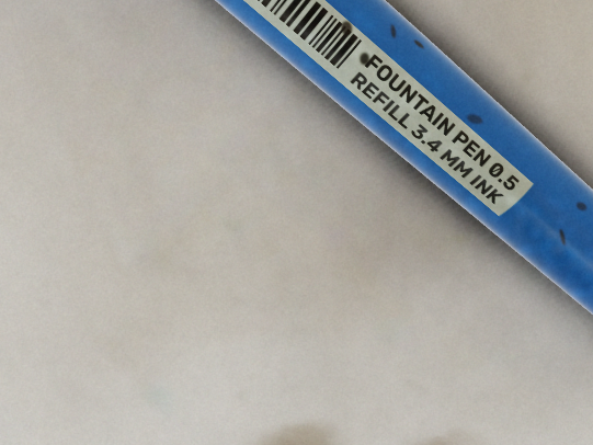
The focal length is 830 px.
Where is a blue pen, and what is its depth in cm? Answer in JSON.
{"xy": [505, 174], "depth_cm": 9.2}
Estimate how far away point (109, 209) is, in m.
0.106
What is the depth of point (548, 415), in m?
0.113
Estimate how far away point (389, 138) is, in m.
0.094
